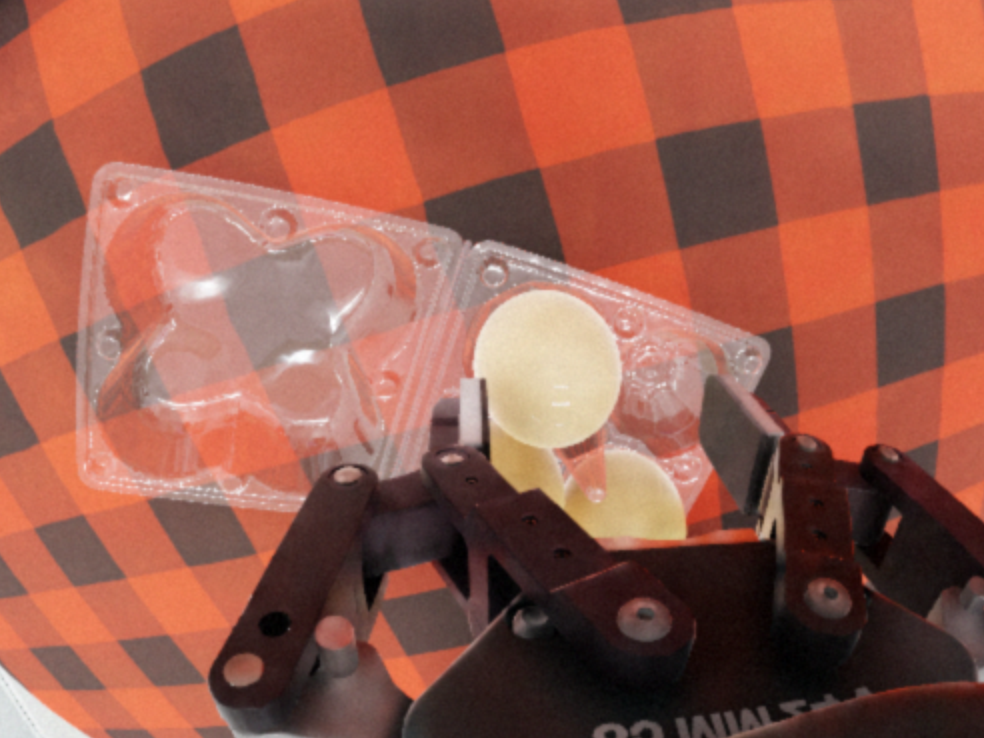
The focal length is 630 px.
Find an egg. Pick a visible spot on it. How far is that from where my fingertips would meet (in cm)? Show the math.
Where the fingertips would meet: at (592, 401), depth ≈ 17.2 cm
Egg: at (539, 397), depth ≈ 16.1 cm
Ahead = object depth - fingertip depth = 16.1 - 17.2 = -1.1 cm
Right of the fingertips ≈ -1.6 cm
Down from the fingertips ≈ -0.1 cm
Straight-line distance = sqrt(ahead^2 + right^2 + down^2) = sqrt((-1.1)^2 + (-1.6)^2 + (-0.1)^2) = 1.9 cm
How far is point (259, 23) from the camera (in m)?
0.169
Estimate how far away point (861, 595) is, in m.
0.073
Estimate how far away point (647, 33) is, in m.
0.176
